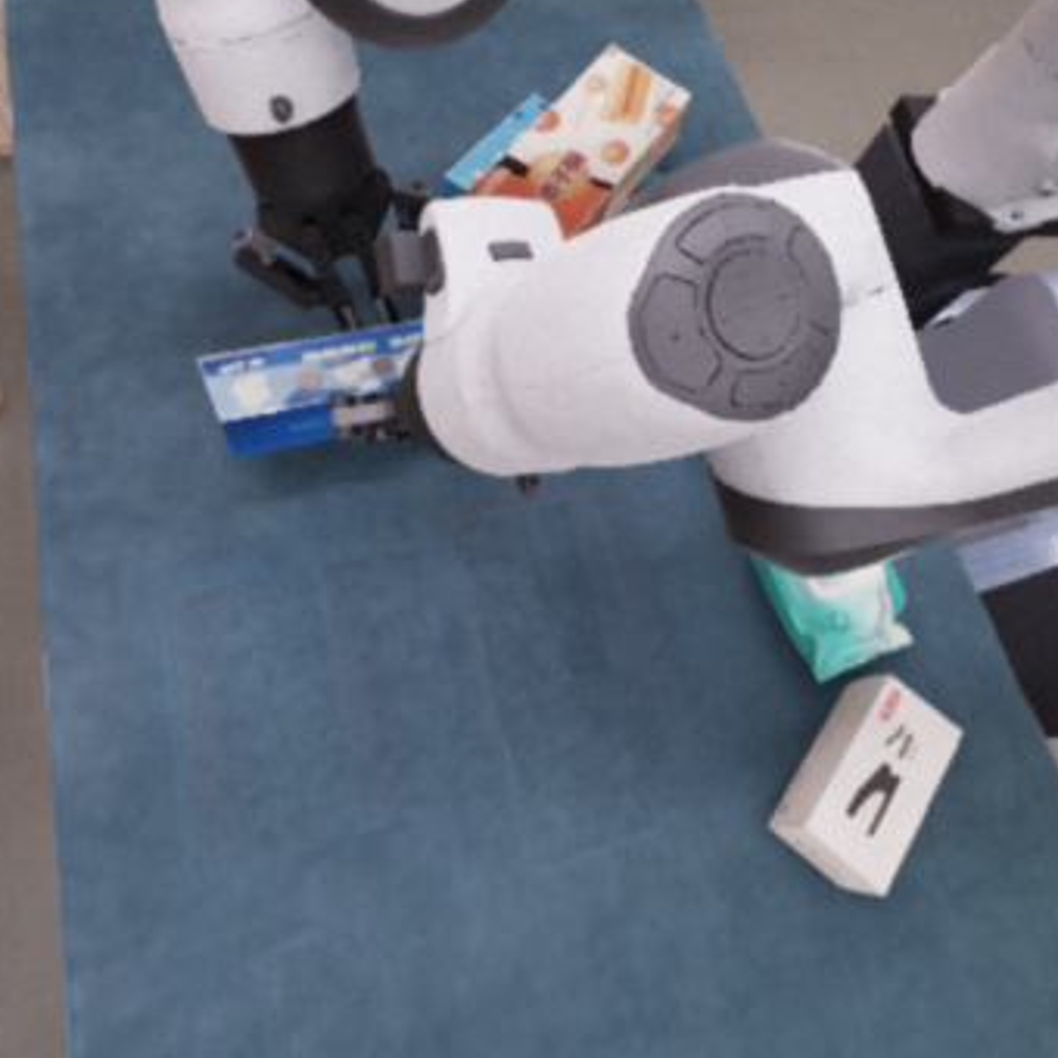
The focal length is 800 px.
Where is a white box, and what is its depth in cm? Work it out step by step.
Position in the image: (869, 773)
Edge pixels: (821, 868), (917, 696)
Size in pixels = √((917 − 821)² + (868 − 696)²) = 197 px
Actual size ≈ 13.5 cm
Distance from the camera = focal length × actual size / size in pixels = 800 × 13.5 / 197 = 54.8 cm
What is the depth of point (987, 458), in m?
0.28
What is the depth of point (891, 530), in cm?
30.5
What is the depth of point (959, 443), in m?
0.29
